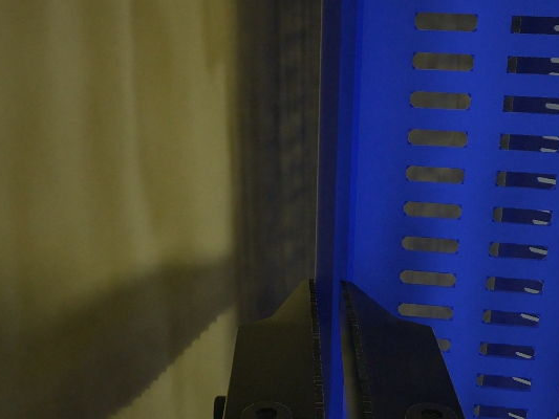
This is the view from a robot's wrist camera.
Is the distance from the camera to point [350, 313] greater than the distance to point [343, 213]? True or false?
false
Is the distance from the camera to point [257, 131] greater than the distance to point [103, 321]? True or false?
true
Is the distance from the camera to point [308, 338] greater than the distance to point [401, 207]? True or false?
false
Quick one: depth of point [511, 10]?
138 millimetres
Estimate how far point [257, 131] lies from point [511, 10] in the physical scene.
55 millimetres
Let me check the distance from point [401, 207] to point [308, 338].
46 millimetres
